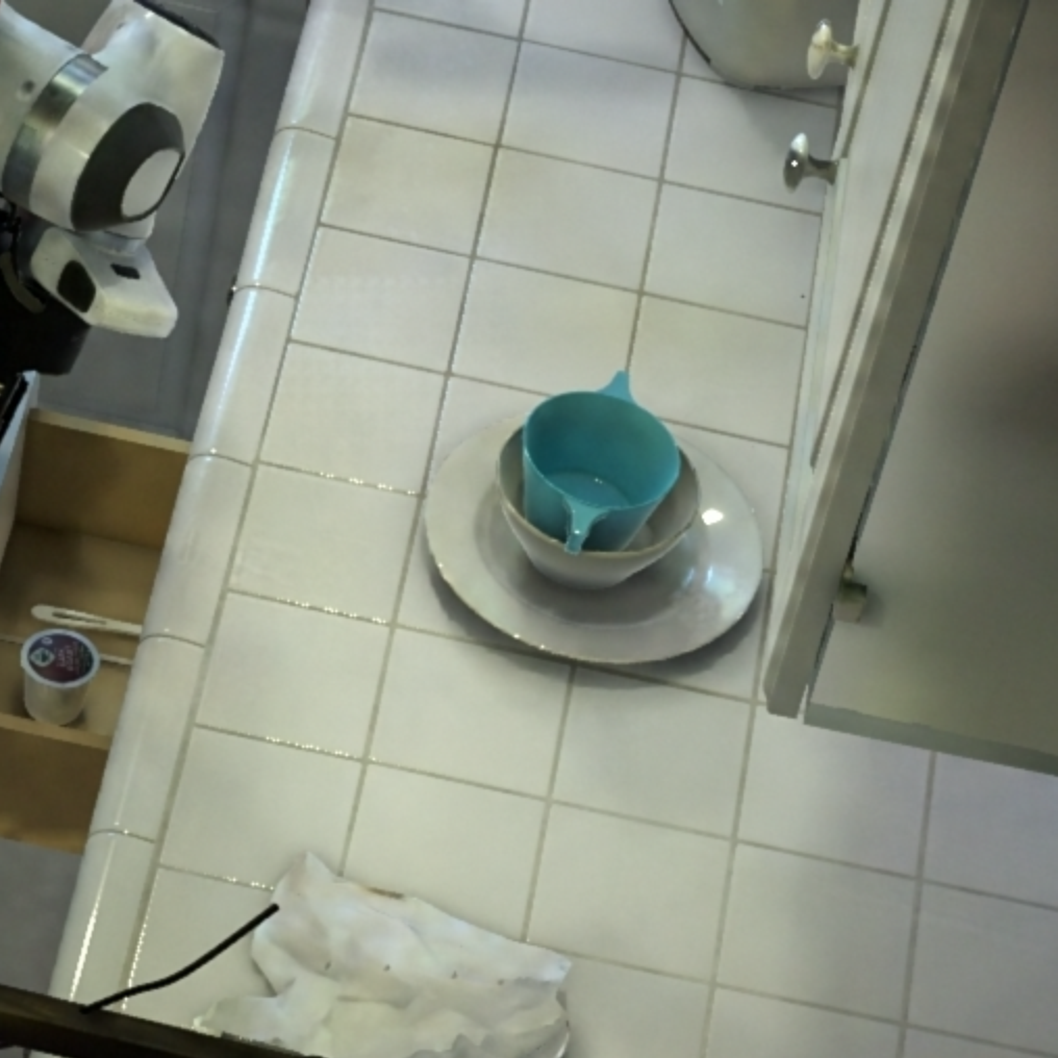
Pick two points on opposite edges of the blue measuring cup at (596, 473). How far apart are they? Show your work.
Real size: about 9.8 cm
Edges: (543, 399), (637, 530)
Apparent size = sqrt((637 - 543)^2 + (530 - 399)^2) = 161 px
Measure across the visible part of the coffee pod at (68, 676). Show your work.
Real size: about 4.3 cm
Edges: (24, 676), (93, 676)
Apparent size = 93 - 24 = 69 px
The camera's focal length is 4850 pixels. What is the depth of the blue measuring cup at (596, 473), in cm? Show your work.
Depth = focal length * real size / apparent size = 4850 * 9.8 / 161 = 295.2 cm
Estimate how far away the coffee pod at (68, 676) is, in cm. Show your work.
Depth = focal length * real size / apparent size = 4850 * 4.3 / 69 = 302.2 cm
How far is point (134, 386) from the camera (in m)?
4.047
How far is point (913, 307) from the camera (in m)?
2.078
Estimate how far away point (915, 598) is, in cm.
220.5
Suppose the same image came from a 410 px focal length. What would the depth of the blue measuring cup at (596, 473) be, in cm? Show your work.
Depth = focal length * real size / apparent size = 410 * 9.8 / 161 = 25.0 cm
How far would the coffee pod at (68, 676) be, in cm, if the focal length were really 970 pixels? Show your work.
Depth = focal length * real size / apparent size = 970 * 4.3 / 69 = 60.4 cm
